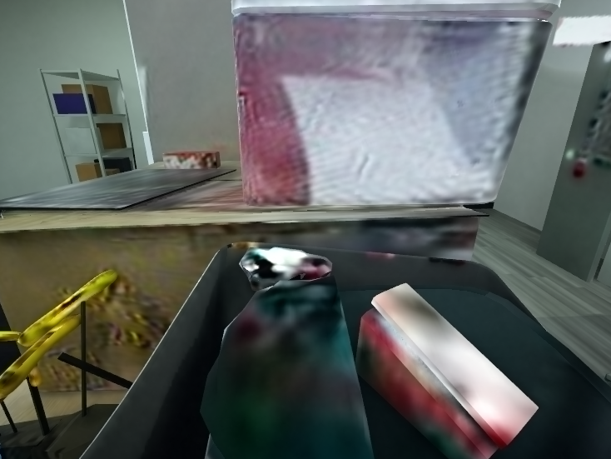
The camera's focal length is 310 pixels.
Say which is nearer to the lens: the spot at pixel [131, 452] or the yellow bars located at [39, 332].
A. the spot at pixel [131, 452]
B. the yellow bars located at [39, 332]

A.

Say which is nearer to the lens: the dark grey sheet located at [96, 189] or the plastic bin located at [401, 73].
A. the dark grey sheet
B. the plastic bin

B.

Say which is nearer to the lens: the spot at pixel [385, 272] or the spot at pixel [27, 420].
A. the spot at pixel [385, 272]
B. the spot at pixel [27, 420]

A.

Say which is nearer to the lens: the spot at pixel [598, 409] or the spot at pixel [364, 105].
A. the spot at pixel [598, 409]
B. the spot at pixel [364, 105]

A.

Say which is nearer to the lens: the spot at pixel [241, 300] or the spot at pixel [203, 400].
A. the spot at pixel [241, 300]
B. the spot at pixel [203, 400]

B.

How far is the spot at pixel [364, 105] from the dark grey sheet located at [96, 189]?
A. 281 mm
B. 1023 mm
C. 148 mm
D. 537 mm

D.

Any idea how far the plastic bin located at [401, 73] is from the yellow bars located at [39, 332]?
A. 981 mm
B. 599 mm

B.

